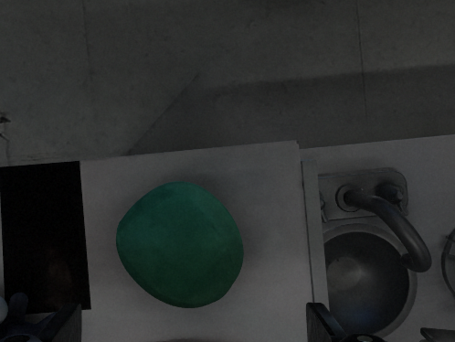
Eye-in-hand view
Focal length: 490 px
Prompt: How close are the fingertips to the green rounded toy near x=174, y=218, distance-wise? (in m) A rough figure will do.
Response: 0.06 m

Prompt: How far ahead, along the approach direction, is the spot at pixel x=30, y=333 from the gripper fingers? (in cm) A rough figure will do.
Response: 8 cm

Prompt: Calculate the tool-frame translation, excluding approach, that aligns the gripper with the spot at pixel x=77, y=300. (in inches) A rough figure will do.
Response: left by 3 in, down by 1 in

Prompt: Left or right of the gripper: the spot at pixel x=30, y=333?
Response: left

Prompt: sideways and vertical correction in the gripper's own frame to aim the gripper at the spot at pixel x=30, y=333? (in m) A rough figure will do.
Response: left by 0.09 m, down by 0.04 m

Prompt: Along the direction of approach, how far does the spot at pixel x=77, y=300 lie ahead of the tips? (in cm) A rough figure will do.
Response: 10 cm

